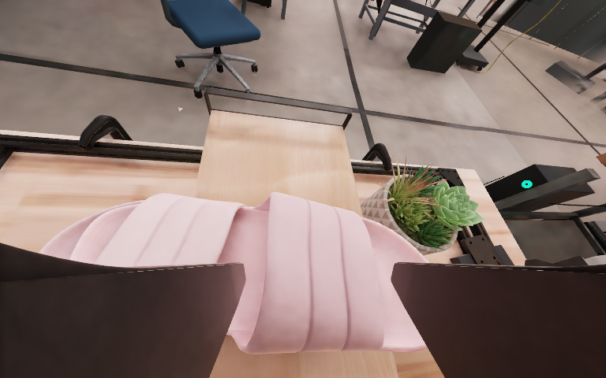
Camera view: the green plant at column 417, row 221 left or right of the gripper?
The lateral correction needed for the green plant is to the right.
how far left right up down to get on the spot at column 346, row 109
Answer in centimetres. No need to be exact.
Aiming the tool tip at the spot at column 346, row 109 without moving forward requires 6 cm to the right and 8 cm up.
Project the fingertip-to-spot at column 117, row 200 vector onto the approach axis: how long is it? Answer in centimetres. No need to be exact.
The remaining forward travel before the fingers are even with the spot at column 117, row 200 is 22 cm.
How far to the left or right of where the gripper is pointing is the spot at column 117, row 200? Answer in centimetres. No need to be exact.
Laterally, the spot at column 117, row 200 lies away from the gripper tips by 32 cm to the left.
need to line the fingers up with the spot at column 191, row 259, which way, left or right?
In the photo, the spot at column 191, row 259 is found to the left of the gripper.
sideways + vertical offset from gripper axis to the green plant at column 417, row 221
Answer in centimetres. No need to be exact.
In the gripper frame, pointing the fingers straight at the green plant at column 417, row 221 calls for a shift of 15 cm to the right and 7 cm down.
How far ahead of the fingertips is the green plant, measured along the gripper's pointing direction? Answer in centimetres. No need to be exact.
The approach depth from the fingertips to the green plant is about 16 cm.
